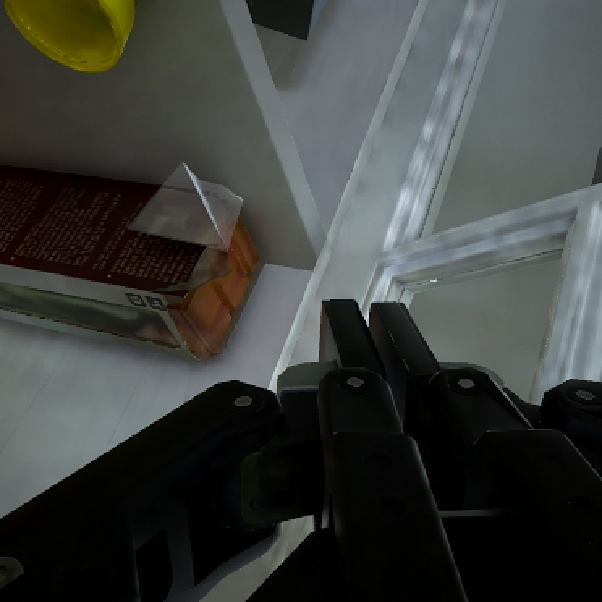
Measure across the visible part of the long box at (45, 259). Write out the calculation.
Actual span ≈ 11.3 cm
Edge pixels: (34, 325), (61, 171)
Apparent span = sqrt((61 - 34)^2 + (325 - 171)^2) = 156 px
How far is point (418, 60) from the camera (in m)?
0.540
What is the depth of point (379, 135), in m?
0.524
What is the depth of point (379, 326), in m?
0.159
